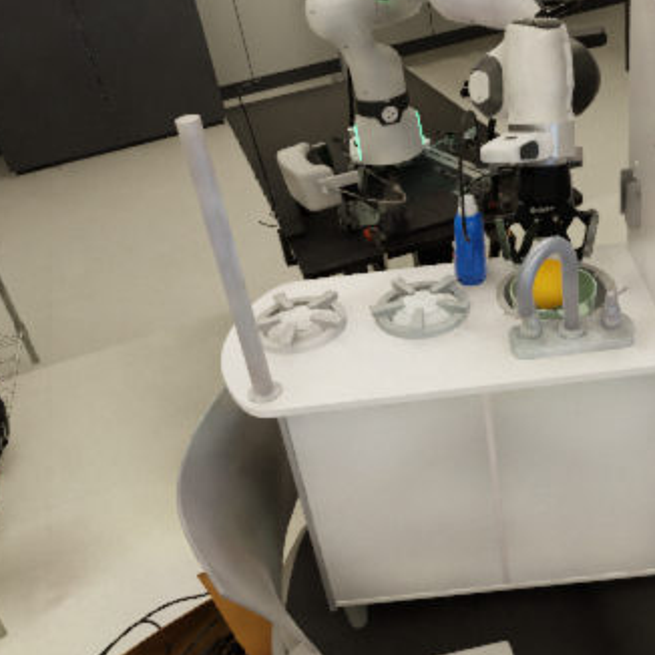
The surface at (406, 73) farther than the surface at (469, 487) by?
154.5 cm

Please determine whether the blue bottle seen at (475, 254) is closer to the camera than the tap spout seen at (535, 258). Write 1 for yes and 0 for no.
0

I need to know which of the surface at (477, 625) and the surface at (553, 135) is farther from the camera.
the surface at (477, 625)

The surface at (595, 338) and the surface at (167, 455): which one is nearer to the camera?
the surface at (595, 338)

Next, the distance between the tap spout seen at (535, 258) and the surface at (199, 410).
182.1 cm

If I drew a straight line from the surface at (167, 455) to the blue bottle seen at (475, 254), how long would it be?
152.7 cm

